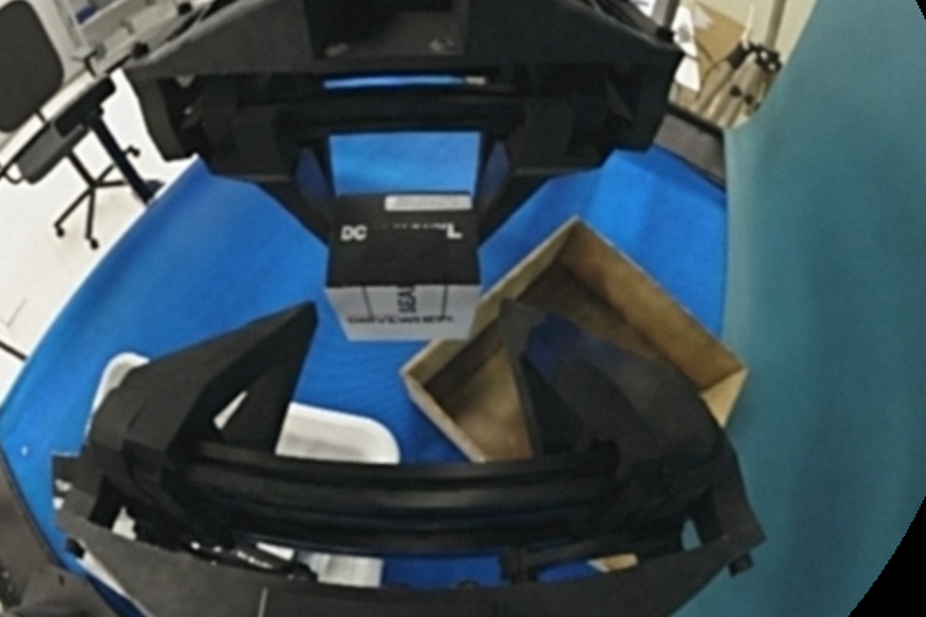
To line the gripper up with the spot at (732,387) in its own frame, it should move 0.273 m to the right and 0.126 m down.
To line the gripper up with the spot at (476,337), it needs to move 0.055 m to the right.
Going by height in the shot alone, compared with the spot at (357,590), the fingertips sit higher.
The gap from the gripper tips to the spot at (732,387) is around 0.303 m.
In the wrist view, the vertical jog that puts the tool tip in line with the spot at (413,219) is 0.028 m up.
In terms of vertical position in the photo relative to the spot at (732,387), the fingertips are further up.
